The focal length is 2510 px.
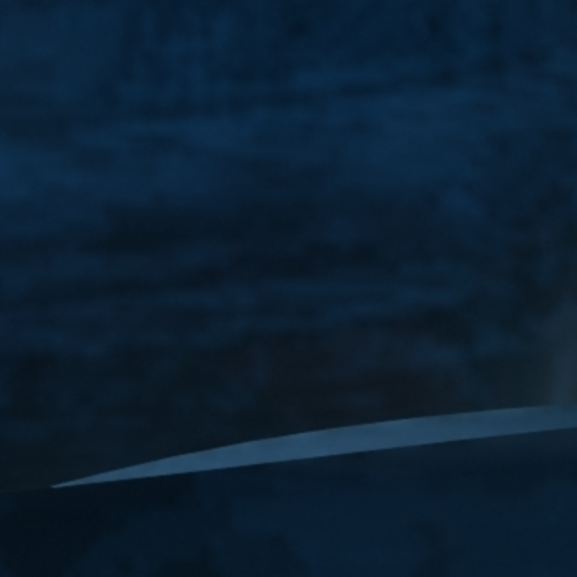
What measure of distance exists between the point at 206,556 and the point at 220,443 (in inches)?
2.48

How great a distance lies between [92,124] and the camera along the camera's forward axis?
0.234 metres

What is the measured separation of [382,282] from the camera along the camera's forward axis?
251 millimetres

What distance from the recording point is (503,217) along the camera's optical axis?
0.816 ft

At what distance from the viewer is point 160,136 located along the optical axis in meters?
0.236

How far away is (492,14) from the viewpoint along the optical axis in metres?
0.233

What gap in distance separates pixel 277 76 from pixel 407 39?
0.041 ft

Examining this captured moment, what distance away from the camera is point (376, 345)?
258 mm

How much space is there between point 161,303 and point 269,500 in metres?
0.052

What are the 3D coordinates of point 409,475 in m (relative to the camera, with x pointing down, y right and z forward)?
(0.015, 0.009, 0.200)

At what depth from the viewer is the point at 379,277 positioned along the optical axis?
251 mm

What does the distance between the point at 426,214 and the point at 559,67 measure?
20 mm

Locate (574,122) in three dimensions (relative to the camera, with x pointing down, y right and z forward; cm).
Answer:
(-1.6, 2.8, 24.3)

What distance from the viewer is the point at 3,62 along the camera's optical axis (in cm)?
22.9

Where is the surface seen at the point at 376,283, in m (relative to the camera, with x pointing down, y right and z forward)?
(0.000, 0.009, 0.251)

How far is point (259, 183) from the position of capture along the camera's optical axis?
240 millimetres

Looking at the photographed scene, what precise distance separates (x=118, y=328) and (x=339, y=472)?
5.8 centimetres

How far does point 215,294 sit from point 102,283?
0.011 m
